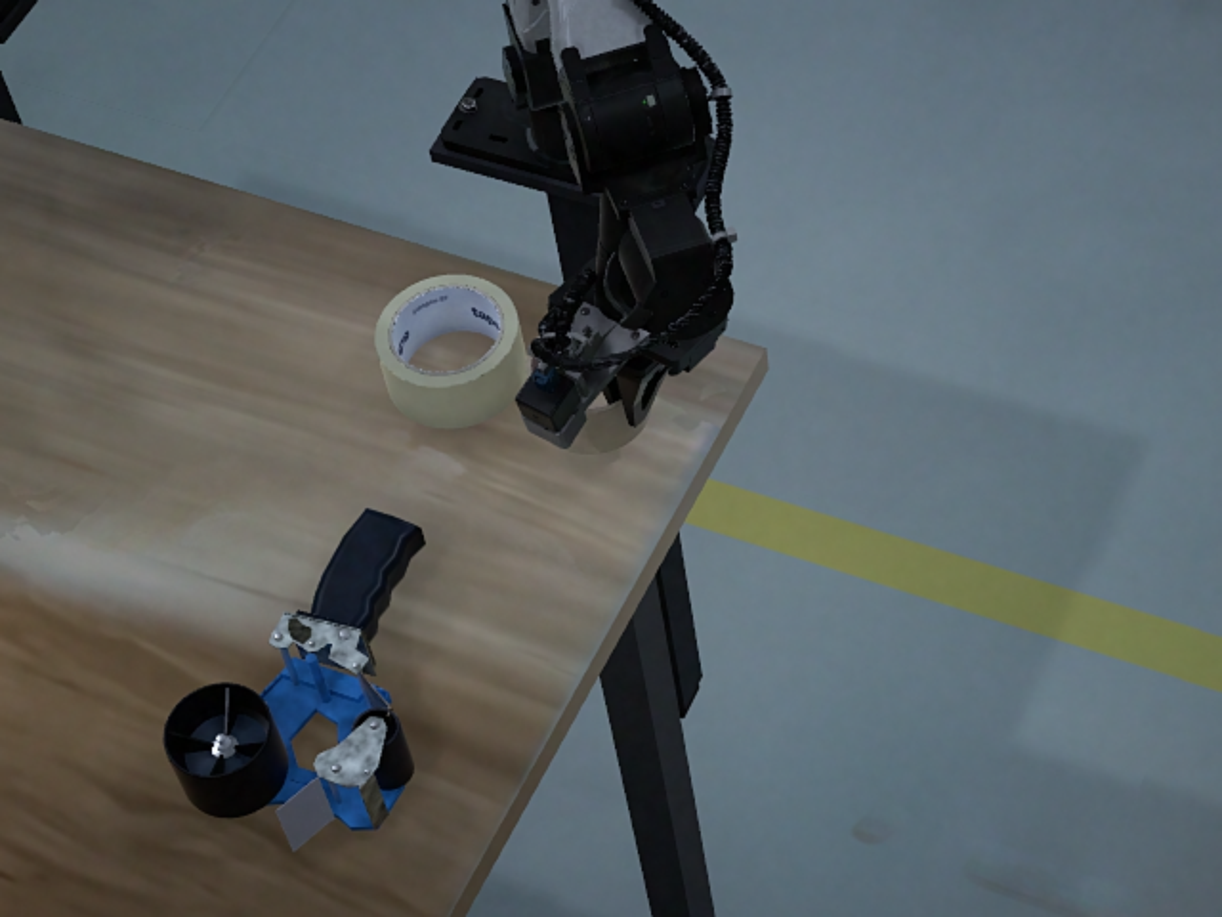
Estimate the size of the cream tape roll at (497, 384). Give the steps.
True size ≈ 11.2 cm
Edge pixels: (431, 277), (473, 425)
Apparent size = √((473 − 431)² + (425 − 277)²) = 154 px
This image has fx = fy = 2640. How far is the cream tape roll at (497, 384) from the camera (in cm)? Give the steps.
Distance from the camera = focal length × true size ÷ apparent size = 2640 × 11.2 ÷ 154 = 192.0 cm
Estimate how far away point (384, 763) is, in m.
1.631
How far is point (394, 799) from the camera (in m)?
1.655
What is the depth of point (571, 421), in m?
1.655
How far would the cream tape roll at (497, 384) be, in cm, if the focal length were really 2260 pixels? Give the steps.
Distance from the camera = focal length × true size ÷ apparent size = 2260 × 11.2 ÷ 154 = 164.4 cm
